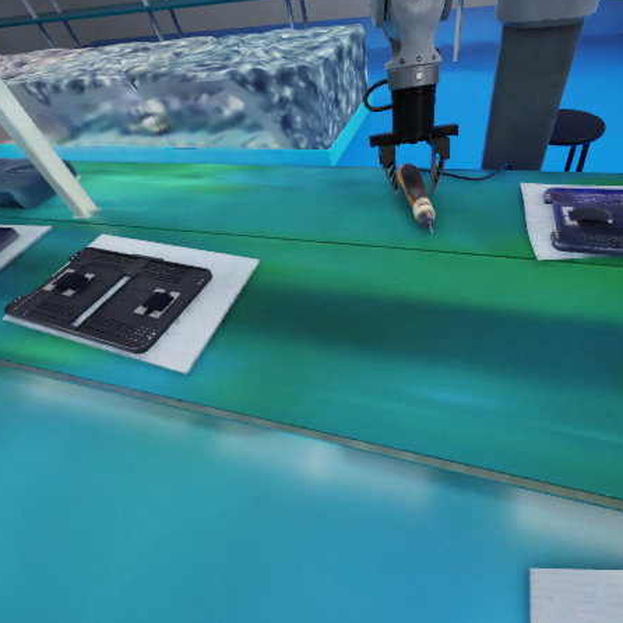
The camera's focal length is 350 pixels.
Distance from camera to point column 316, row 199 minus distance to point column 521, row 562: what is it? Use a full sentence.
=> The difference in camera distance, point column 316, row 199 minus point column 521, row 562, is 16.6 inches.
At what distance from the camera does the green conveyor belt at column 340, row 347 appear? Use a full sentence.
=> From the lens, the green conveyor belt at column 340, row 347 is about 16.9 inches away.
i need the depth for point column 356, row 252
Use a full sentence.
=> The estimated depth of point column 356, row 252 from the camera is 21.5 inches.
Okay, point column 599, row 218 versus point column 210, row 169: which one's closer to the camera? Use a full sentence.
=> Depth-wise, of point column 599, row 218 and point column 210, row 169, the nearer is point column 599, row 218.
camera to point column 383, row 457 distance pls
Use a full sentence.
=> Along the camera's viewing axis, point column 383, row 457 is 12.9 inches out.
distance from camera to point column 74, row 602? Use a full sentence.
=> The range from the camera to point column 74, row 602 is 12.5 inches.
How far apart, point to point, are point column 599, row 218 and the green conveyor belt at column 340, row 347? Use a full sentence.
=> The actual distance between point column 599, row 218 and the green conveyor belt at column 340, row 347 is close to 16.9 inches.
